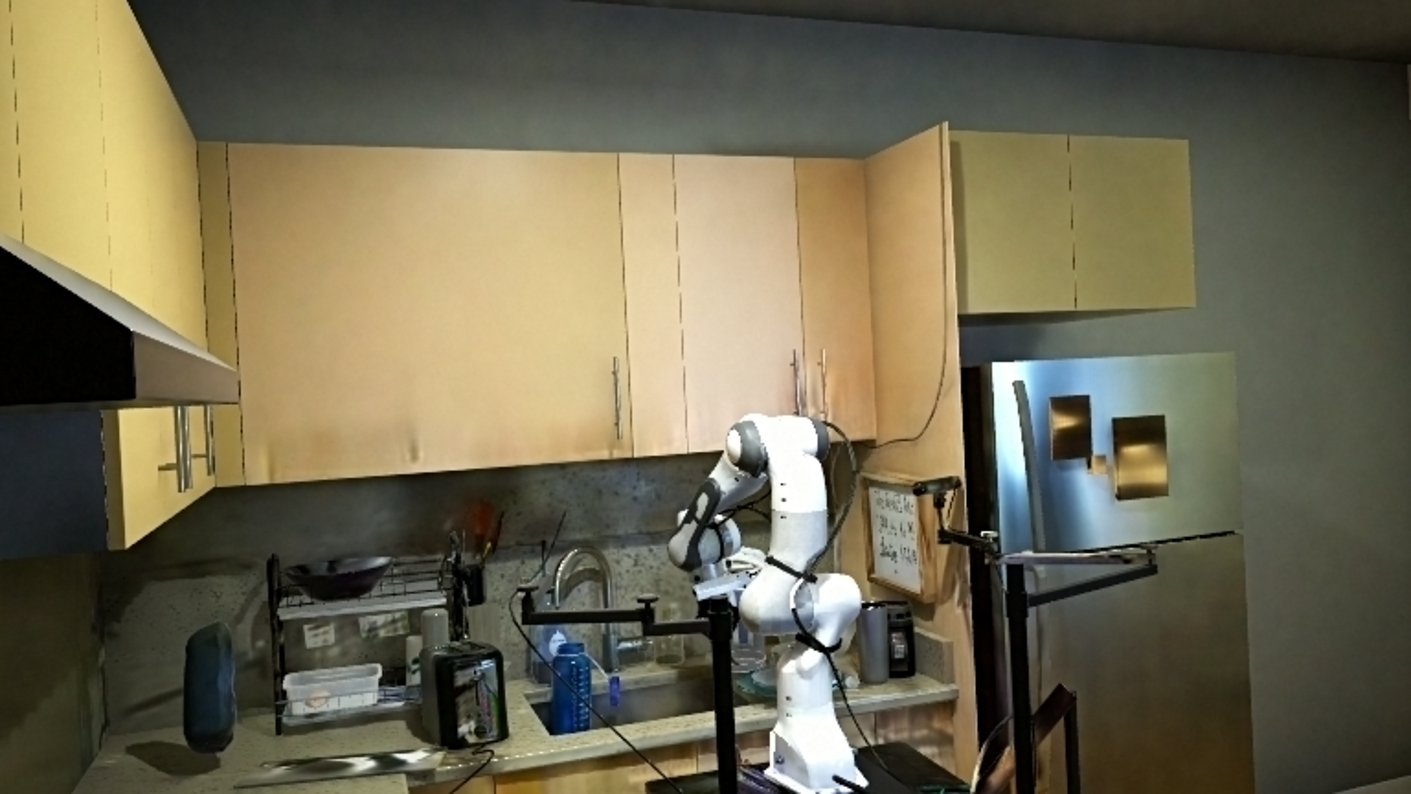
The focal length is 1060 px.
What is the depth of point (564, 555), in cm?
274.2
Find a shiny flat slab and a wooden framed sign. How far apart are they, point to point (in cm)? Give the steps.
Shiny flat slab: at (276, 772), depth ≈ 217.2 cm
Wooden framed sign: at (912, 561), depth ≈ 271.4 cm
Difference in the image plane ≈ 144.8 cm
Depth difference = 271.4 - 217.2 = 54.2 cm
Straight-line distance = sqrt(difference in the image plane^2 + depth difference^2) = sqrt(144.8^2 + 54.2^2) = 154.6 cm
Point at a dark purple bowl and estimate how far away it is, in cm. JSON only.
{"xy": [351, 579], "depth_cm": 247.3}
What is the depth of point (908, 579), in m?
2.740
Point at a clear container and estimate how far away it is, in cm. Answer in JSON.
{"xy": [349, 680], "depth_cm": 246.5}
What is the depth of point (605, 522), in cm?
291.6
